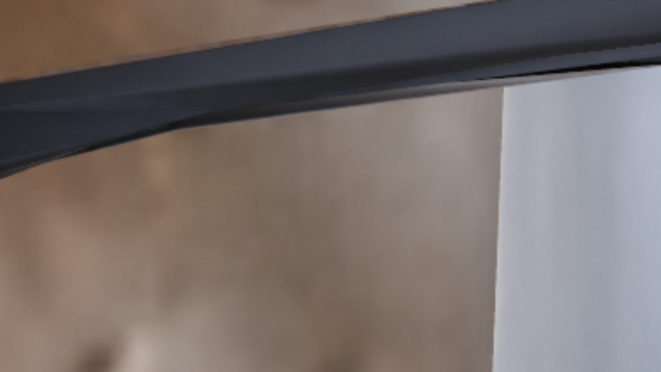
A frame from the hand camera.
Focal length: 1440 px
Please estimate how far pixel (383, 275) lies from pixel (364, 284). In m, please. 0.003 m.
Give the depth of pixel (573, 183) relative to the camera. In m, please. 0.134 m.
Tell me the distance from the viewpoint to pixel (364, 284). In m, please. 0.183 m.
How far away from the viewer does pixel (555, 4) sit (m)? 0.067 m.
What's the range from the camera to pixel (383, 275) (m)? 0.183 m.
